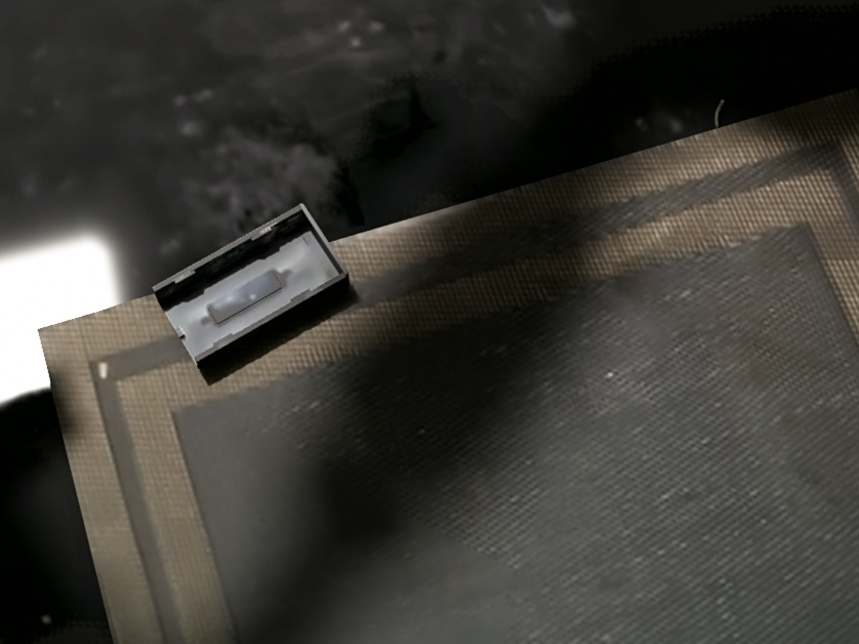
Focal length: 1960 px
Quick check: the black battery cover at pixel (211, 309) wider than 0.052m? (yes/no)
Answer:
no
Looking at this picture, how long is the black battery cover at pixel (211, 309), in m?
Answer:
0.064
